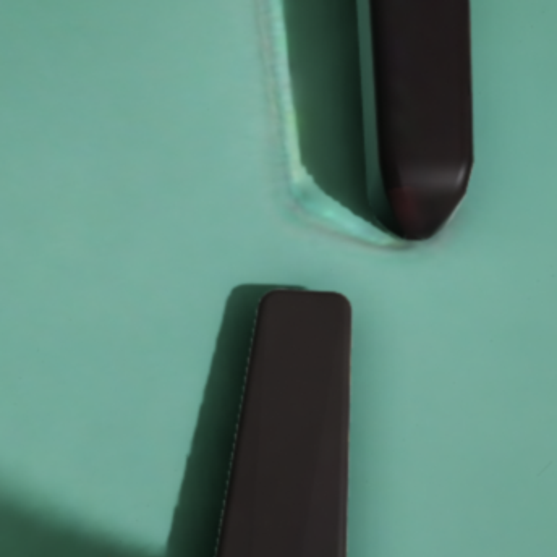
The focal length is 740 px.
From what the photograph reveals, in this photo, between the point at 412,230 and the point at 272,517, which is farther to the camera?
the point at 412,230

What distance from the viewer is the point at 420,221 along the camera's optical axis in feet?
0.398

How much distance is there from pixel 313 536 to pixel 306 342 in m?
0.028

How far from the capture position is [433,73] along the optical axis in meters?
0.121

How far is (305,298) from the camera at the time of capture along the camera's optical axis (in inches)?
4.51

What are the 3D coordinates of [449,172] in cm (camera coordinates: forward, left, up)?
(11.7, -2.7, 1.7)

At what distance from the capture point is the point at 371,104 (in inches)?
4.90

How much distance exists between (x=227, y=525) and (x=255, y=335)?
2.8cm

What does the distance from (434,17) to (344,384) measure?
64 millimetres

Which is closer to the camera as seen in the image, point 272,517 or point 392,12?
point 272,517

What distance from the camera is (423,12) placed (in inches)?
4.93

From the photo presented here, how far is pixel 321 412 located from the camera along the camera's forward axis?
0.107 m

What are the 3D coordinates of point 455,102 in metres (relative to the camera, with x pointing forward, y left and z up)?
(0.120, -0.028, 0.028)

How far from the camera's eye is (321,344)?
0.111 meters

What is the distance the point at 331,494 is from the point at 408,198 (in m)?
0.047

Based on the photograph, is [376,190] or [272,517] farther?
[376,190]

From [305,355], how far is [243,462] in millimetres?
18

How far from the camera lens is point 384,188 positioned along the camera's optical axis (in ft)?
0.389

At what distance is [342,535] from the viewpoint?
0.099 meters

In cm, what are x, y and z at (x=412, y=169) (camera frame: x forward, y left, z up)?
(11.7, -2.1, 1.7)

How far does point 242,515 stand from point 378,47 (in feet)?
0.253
